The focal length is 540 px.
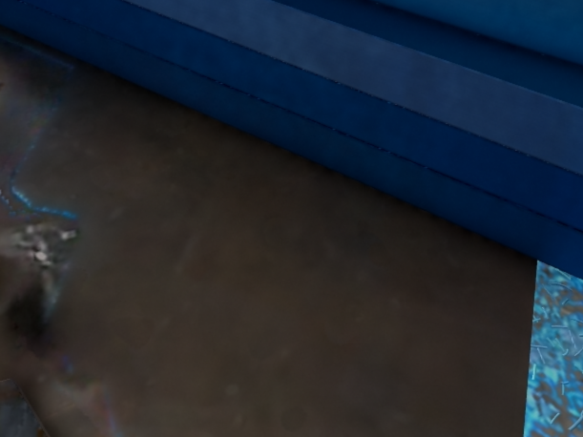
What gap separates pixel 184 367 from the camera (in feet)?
0.785

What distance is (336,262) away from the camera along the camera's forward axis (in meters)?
0.271

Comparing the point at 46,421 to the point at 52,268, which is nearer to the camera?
the point at 46,421

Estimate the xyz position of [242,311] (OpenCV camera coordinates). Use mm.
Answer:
(-23, 44, 255)

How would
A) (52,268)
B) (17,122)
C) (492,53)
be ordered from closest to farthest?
1. (492,53)
2. (52,268)
3. (17,122)

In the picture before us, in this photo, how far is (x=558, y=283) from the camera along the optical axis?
1082 mm

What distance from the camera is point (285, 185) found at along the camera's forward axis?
0.973 feet

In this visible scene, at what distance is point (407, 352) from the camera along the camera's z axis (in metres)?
0.247

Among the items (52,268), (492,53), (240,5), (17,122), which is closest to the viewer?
(492,53)

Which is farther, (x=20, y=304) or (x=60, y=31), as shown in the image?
(x=60, y=31)

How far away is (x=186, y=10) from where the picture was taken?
0.262 meters

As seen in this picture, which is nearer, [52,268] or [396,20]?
[396,20]

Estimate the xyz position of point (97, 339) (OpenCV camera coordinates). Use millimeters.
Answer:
(-88, 55, 245)

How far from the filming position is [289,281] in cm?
26.4

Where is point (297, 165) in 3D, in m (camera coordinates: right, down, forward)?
(0.003, -0.030, 0.305)

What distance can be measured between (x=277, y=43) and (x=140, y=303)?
140 mm

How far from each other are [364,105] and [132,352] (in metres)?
0.156

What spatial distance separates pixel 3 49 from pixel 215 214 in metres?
0.203

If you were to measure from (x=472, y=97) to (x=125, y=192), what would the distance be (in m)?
0.183

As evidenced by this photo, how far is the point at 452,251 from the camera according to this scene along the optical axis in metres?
0.277

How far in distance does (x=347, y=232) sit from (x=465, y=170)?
0.217ft

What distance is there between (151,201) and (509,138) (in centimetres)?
18.0

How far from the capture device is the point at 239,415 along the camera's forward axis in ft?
0.753
